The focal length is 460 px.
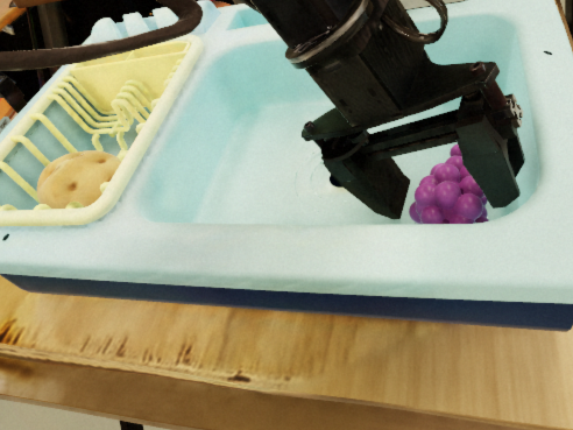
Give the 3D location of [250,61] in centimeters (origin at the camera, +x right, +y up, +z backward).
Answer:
(-2.7, 11.7, -34.0)

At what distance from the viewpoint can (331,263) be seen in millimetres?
192

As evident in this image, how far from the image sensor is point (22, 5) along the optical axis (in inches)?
21.53

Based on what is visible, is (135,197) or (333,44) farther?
(135,197)

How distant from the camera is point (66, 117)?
375mm

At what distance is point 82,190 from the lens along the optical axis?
29.4 cm

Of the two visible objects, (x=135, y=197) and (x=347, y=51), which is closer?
(x=347, y=51)

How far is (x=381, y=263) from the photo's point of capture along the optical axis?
0.185 metres

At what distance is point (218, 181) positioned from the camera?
0.333m

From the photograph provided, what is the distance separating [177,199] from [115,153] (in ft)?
0.402

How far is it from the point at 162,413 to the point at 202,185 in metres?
0.142

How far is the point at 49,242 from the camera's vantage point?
0.253 metres

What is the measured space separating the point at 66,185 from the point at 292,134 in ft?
0.520

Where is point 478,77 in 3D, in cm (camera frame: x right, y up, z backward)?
(7.2, 5.1, -16.6)

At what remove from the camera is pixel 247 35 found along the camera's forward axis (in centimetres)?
33.7

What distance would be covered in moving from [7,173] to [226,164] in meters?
0.149

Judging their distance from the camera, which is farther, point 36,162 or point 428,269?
point 36,162

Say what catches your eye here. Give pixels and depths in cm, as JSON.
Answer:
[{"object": "yellow dish rack", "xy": [128, 82], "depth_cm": 35.6}]
